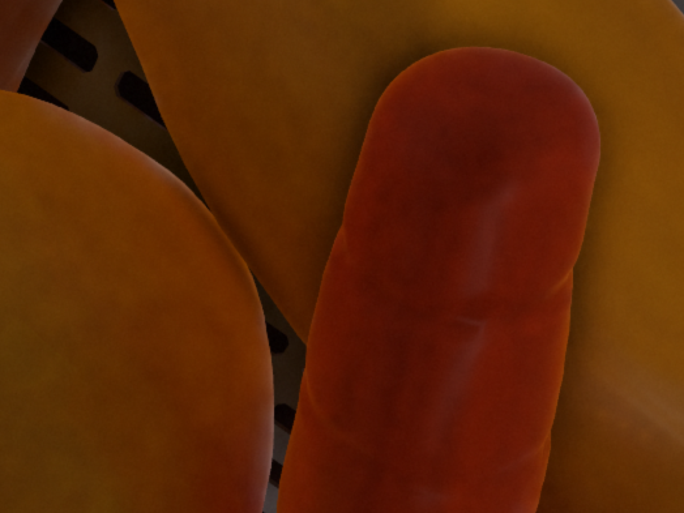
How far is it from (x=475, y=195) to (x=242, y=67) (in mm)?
31

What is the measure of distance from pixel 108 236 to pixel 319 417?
0.066 feet

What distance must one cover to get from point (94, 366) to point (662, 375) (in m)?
0.038

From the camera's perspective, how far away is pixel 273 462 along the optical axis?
0.118 metres

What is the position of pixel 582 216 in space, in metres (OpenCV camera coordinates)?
(0.010, -0.002, 0.029)

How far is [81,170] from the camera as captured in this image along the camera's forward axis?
0.051m

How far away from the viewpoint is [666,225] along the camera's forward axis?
47mm

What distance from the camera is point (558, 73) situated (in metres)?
0.029

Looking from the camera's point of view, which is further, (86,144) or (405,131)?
(86,144)

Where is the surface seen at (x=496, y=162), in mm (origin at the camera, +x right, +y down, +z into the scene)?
(6, -4, 26)

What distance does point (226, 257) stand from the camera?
6.0cm

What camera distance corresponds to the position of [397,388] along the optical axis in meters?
0.032

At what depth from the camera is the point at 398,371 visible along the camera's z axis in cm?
3.2

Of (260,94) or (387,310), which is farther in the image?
(260,94)

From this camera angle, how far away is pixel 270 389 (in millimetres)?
61

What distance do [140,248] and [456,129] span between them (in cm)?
3.0

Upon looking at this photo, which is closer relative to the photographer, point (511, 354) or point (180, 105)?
point (511, 354)
